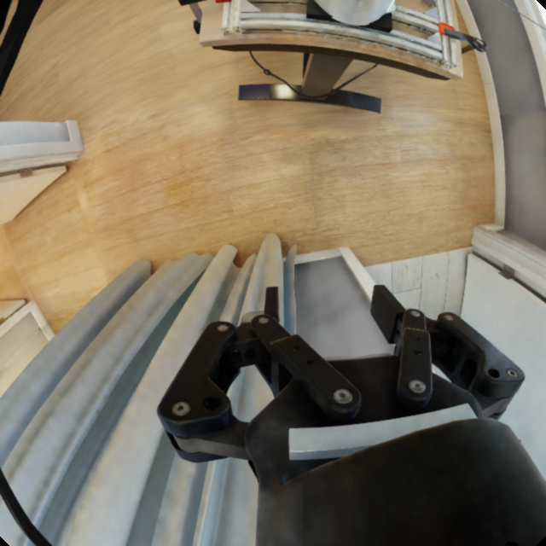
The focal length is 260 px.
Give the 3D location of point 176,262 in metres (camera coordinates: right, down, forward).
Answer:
(-0.502, -0.055, 1.292)

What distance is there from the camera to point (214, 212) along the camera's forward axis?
4.183 ft

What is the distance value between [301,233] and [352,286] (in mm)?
457

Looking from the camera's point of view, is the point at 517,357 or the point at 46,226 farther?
the point at 46,226

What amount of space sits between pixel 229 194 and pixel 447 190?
1.184 m

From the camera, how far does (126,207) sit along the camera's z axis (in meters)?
1.268

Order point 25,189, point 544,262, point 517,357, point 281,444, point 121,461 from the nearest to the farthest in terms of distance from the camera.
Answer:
point 281,444
point 121,461
point 544,262
point 517,357
point 25,189

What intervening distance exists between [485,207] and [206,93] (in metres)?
1.684

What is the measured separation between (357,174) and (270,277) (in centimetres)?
74.2

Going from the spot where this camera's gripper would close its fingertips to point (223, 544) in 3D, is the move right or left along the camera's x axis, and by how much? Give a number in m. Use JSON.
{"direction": "left", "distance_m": 0.095}

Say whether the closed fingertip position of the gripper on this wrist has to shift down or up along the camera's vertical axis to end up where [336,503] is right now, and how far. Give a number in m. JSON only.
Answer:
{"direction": "down", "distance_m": 0.023}

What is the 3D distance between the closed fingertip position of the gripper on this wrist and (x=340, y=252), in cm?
112.9

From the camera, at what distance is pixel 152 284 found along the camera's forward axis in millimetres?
1059

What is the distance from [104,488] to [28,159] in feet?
4.357

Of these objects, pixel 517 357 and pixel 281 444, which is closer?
pixel 281 444

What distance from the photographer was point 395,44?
345mm

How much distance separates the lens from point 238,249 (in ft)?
4.434

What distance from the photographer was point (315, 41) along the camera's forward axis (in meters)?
0.385

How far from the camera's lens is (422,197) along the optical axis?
1.200 m

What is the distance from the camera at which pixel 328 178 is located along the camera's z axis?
1.193 metres

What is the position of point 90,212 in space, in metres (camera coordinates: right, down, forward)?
(-1.100, -0.362, 1.277)

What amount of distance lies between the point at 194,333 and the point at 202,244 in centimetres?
77.0

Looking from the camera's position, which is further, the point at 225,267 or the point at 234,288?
the point at 225,267

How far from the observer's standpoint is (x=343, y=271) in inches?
42.96

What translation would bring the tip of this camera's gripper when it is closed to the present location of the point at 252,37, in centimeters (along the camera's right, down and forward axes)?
(-7.7, -50.0, 21.2)

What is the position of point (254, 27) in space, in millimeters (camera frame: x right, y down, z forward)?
(-36, -479, 350)

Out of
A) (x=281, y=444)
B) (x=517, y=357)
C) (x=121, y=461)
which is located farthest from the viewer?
(x=517, y=357)
